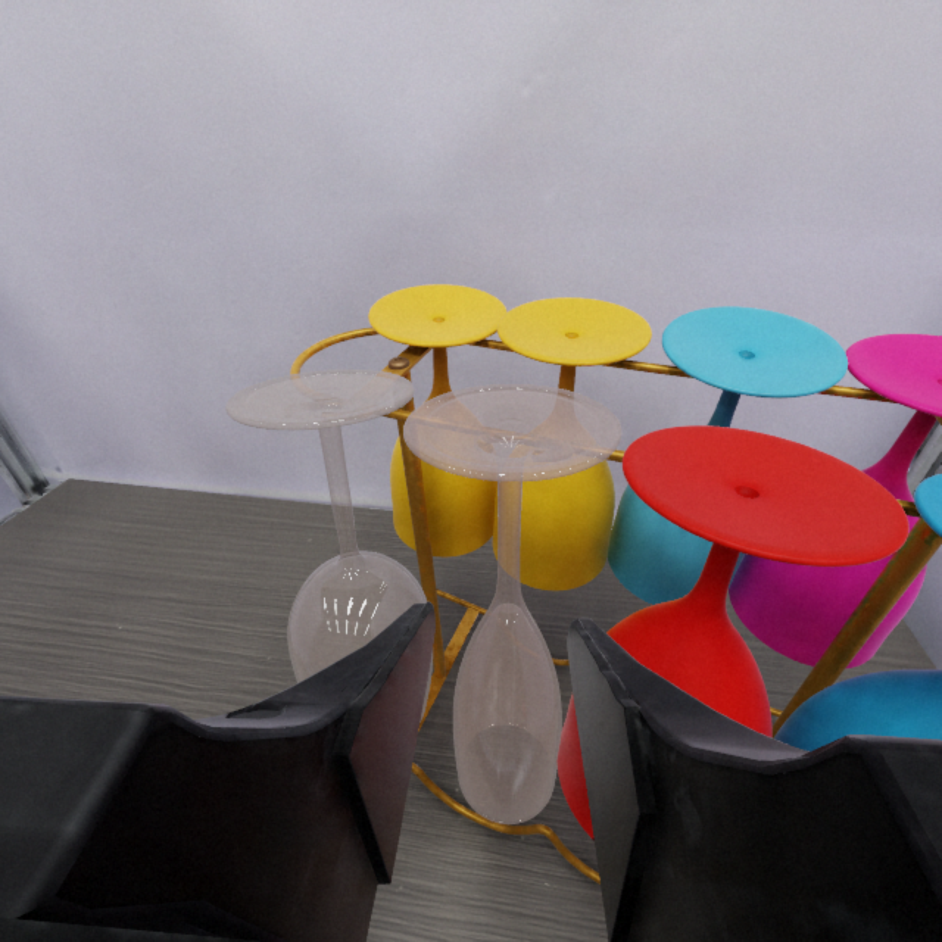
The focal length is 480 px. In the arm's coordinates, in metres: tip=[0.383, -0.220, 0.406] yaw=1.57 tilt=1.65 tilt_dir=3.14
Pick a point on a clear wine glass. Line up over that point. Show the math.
Clear wine glass: pixel (515, 676)
Where the gripper would land: (489, 909)
Error right in the image ≈ 0.008 m
Error up in the image ≈ 0.023 m
Image right, in the arm's axes = (cos(yaw), sin(yaw)) = (cos(1.57), sin(1.57)) = (0.001, 1.000)
Image up, in the arm's axes = (-sin(yaw), cos(yaw)) = (-1.000, 0.001)
Move = error right * image right + error up * image up = 0.008 * (0.001, 1.000) + 0.023 * (-1.000, 0.001) = (-0.023, 0.008) m
Goal = tip + move = (0.383, -0.220) + (-0.023, 0.008) = (0.360, -0.212) m
Length of the move = sqrt((-0.023)^2 + 0.008^2) = 0.024 m
Lined up before moving (within 0.02 m)? 0.024 >= 0.02, so no
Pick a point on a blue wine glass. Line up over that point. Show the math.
Blue wine glass: pixel (742, 365)
Where the gripper would land: (489, 909)
Error right in the image ≈ 0.106 m
Error up in the image ≈ 0.117 m
Image right, in the arm's axes = (cos(yaw), sin(yaw)) = (cos(1.57), sin(1.57)) = (0.001, 1.000)
Image up, in the arm's axes = (-sin(yaw), cos(yaw)) = (-1.000, 0.001)
Move = error right * image right + error up * image up = 0.106 * (0.001, 1.000) + 0.117 * (-1.000, 0.001) = (-0.117, 0.106) m
Goal = tip + move = (0.383, -0.220) + (-0.117, 0.106) = (0.266, -0.114) m
Length of the move = sqrt((-0.117)^2 + 0.106^2) = 0.158 m
Lined up before moving (within 0.02 m)? 0.158 >= 0.02, so no
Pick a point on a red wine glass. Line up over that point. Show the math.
Red wine glass: pixel (777, 501)
Where the gripper would land: (489, 909)
Error right in the image ≈ 0.082 m
Error up in the image ≈ 0.026 m
Image right, in the arm's axes = (cos(yaw), sin(yaw)) = (cos(1.57), sin(1.57)) = (0.001, 1.000)
Image up, in the arm's axes = (-sin(yaw), cos(yaw)) = (-1.000, 0.001)
Move = error right * image right + error up * image up = 0.082 * (0.001, 1.000) + 0.026 * (-1.000, 0.001) = (-0.026, 0.082) m
Goal = tip + move = (0.383, -0.220) + (-0.026, 0.082) = (0.357, -0.138) m
Length of the move = sqrt((-0.026)^2 + 0.082^2) = 0.086 m
Lined up before moving (within 0.02 m)? 0.086 >= 0.02, so no
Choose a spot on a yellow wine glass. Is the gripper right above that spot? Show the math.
Yellow wine glass: pixel (457, 306)
Where the gripper would land: (489, 909)
Error right in the image ≈ -0.027 m
Error up in the image ≈ 0.186 m
Image right, in the arm's axes = (cos(yaw), sin(yaw)) = (cos(1.57), sin(1.57)) = (0.001, 1.000)
Image up, in the arm's axes = (-sin(yaw), cos(yaw)) = (-1.000, 0.001)
Move = error right * image right + error up * image up = -0.027 * (0.001, 1.000) + 0.186 * (-1.000, 0.001) = (-0.186, -0.027) m
Goal = tip + move = (0.383, -0.220) + (-0.186, -0.027) = (0.197, -0.247) m
Length of the move = sqrt((-0.186)^2 + (-0.027)^2) = 0.188 m
Lined up (within 0.02 m)? 0.188 >= 0.02, so no
